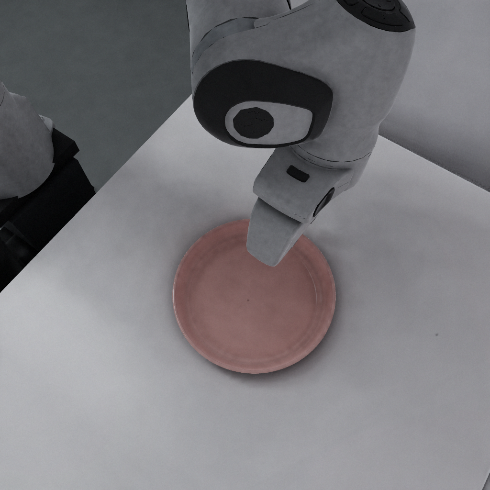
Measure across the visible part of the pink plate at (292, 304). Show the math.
Physical span ≈ 19.6 cm
Edges: (175, 275), (331, 321)
Span in the image = √((331 − 175)² + (321 − 275)²) = 163 px
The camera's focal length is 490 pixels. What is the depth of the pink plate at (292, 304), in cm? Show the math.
Depth = focal length × physical span / span in the image = 490 × 19.6 / 163 = 58.9 cm
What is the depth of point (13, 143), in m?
0.665
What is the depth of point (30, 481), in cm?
52.3
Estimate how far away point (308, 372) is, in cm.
57.0
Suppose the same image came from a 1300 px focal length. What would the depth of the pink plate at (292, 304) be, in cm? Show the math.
Depth = focal length × physical span / span in the image = 1300 × 19.6 / 163 = 156.3 cm
